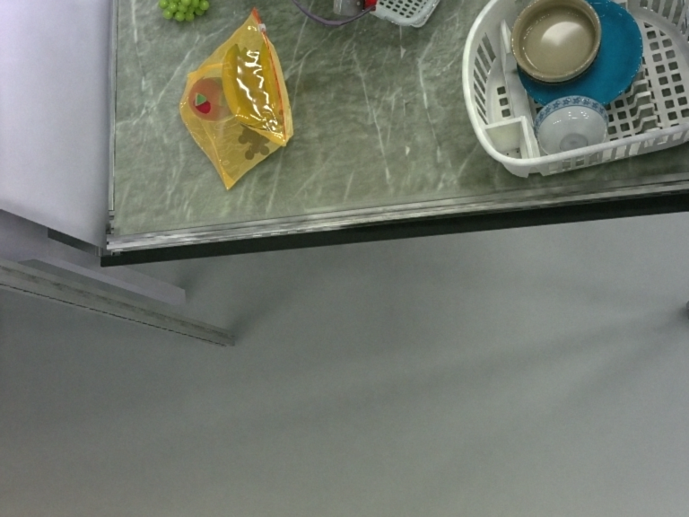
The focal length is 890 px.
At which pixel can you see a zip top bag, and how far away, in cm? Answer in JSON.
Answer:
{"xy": [239, 100], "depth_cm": 160.6}

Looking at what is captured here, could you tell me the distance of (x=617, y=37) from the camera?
1.497 metres

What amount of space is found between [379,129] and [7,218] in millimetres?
761

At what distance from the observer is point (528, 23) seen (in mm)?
1518

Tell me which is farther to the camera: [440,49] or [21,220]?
[21,220]

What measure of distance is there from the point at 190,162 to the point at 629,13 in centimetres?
85.8

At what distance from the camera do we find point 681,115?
4.960 feet

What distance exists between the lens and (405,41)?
1687mm

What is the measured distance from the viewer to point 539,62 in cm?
150.6

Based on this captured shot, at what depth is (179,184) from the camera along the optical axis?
1755 millimetres

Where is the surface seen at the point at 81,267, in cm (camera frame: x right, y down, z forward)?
(-60.4, 2.2, 203.2)

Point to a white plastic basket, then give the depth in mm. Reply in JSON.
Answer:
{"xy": [427, 8], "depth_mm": 1568}

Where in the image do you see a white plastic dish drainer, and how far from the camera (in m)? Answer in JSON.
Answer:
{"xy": [524, 140], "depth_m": 1.481}

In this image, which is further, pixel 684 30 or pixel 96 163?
pixel 96 163

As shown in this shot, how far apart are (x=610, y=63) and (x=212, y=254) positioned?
33.02 inches

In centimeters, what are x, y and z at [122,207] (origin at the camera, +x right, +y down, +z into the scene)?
(-44.6, -10.2, 177.9)

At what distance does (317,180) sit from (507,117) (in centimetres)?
37.1

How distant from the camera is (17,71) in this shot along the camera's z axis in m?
1.576

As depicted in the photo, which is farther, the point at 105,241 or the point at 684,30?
the point at 105,241

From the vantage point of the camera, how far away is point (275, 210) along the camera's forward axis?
1688 mm
